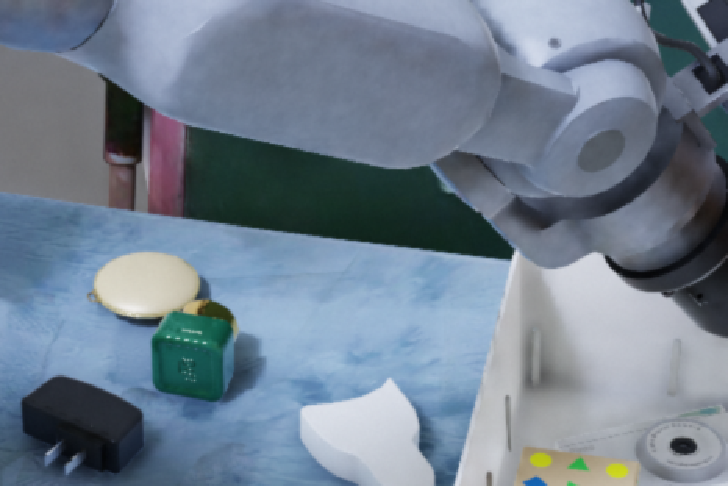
For the green bottle at (185, 361), the width is 0.05 m.
A gripper closing on the black block at (75, 427) needs an opening of about 0.06 m.
